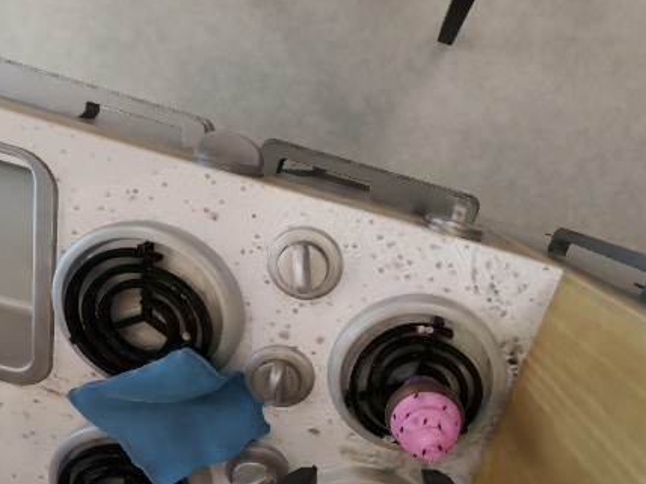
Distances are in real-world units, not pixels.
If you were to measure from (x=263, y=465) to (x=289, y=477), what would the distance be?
15.5 cm

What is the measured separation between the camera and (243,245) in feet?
0.82

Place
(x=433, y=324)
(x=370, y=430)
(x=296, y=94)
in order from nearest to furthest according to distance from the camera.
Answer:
(x=433, y=324) < (x=370, y=430) < (x=296, y=94)

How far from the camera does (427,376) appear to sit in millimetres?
224

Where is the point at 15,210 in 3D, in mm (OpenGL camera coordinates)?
(-264, 26, -362)

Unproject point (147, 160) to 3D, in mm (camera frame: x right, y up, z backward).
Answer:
(-110, 53, -253)

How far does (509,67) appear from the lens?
0.69 m

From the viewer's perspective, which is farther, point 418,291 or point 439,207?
point 439,207

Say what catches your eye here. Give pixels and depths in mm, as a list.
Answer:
- pink cupcake [430,415]: 182 mm
- blue cloth [160,400]: 256 mm
- stove knob [273,382]: 247 mm

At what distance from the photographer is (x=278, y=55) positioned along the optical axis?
2.627 ft

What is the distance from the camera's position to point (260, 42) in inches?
31.65

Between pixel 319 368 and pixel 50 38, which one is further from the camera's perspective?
pixel 50 38

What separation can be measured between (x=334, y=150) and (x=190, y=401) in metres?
0.66

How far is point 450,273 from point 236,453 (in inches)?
8.80

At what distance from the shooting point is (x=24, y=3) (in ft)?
2.94

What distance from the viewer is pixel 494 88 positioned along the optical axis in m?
0.71

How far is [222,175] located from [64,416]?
24.8cm

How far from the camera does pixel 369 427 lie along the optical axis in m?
0.24
